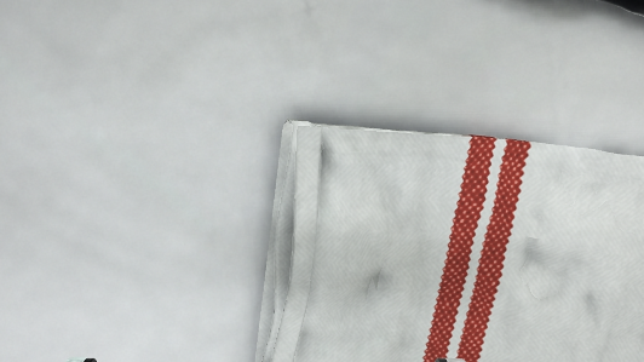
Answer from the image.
Q1. Report the depth value at the point at [379, 148]. Use inches. Number only.
A1. 9.1

Q2. Along the viewing direction, how far away is the point at [213, 0] (inches)? Number only.
A2. 8.8

Q3. What is the true 3D distance from the point at [213, 0] to the point at [471, 79] (inches)? Number only.
A3. 3.7

Q4. How much distance separates the camera from the point at [201, 85] (inches)? Number only.
A4. 9.1

Q5. How far is the point at [379, 148] to the point at [201, 85] (inches)? Number only.
A5. 2.6

Q6. Tell me the distance from the viewpoint to the point at [371, 331]. Use inches. Number only.
A6. 10.1

